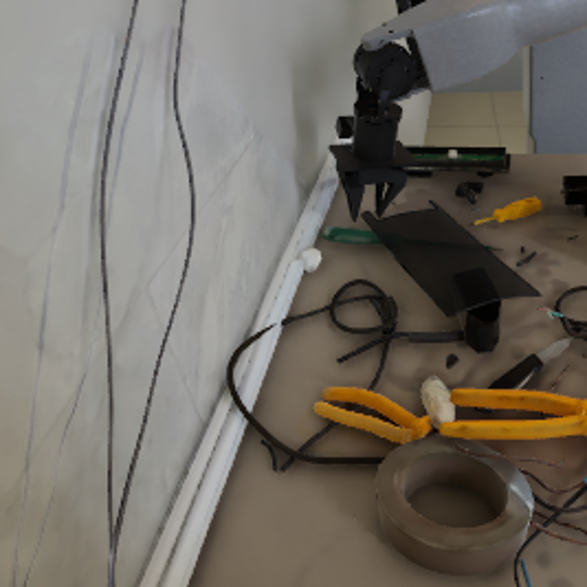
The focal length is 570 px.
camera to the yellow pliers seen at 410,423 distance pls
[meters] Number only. 0.505
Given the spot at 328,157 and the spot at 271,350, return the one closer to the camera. spot at 271,350
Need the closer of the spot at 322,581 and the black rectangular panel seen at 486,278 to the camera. spot at 322,581
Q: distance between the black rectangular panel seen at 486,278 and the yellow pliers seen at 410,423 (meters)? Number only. 0.203
